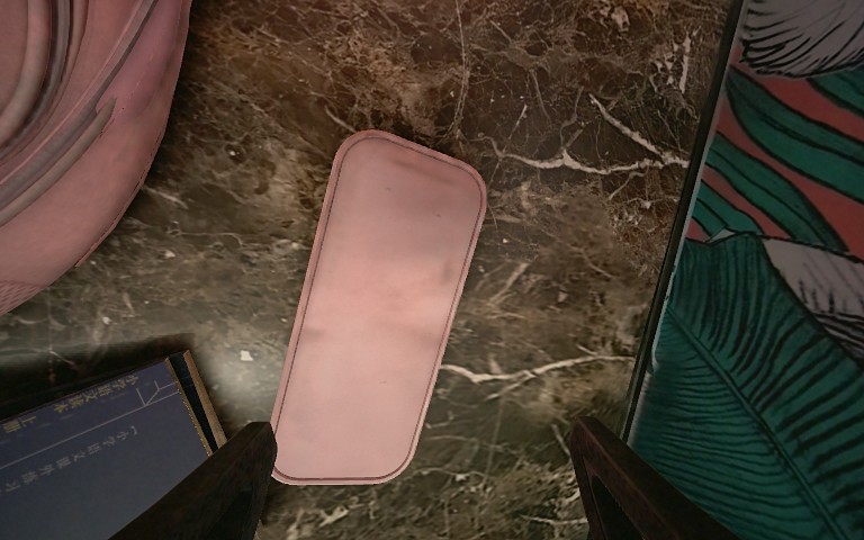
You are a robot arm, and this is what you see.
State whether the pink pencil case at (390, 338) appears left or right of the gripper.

left

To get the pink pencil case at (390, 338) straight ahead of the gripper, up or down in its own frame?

down

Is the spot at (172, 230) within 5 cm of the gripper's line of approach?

no

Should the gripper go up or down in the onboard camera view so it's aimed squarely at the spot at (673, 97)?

up

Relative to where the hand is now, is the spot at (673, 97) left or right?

right

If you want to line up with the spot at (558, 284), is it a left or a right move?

right

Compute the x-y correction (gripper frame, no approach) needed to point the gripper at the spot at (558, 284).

10.7 cm to the right; 3.7 cm down

